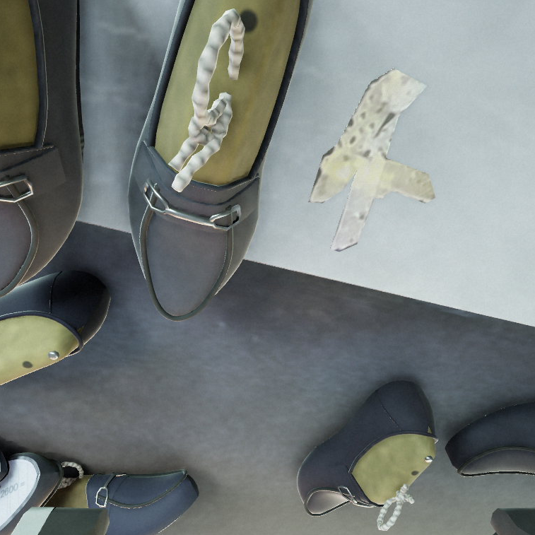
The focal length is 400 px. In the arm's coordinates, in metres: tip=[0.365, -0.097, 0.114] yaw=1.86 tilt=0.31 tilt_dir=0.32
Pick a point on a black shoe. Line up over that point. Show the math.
Black shoe: pixel (351, 470)
Going straight down, the gripper lands at: (259, 183)
Error right in the picture: about 0.109 m
Error up in the picture: about -0.343 m
Picture right, in the arm's axes = (cos(yaw), sin(yaw)) = (cos(1.86), sin(1.86)) = (-0.285, 0.958)
Picture up, in the arm's axes = (-sin(yaw), cos(yaw)) = (-0.958, -0.285)
Move = error right * picture right + error up * picture up = 0.109 * (-0.285, 0.958) + (-0.343) * (-0.958, -0.285) = (0.298, 0.202) m
New position = tip + move = (0.365, -0.097) + (0.298, 0.202) = (0.663, 0.105) m
Distance to move = sqrt(0.298^2 + 0.202^2) = 0.360 m
Lined up already (within 0.02 m)? 0.360 >= 0.02, so no
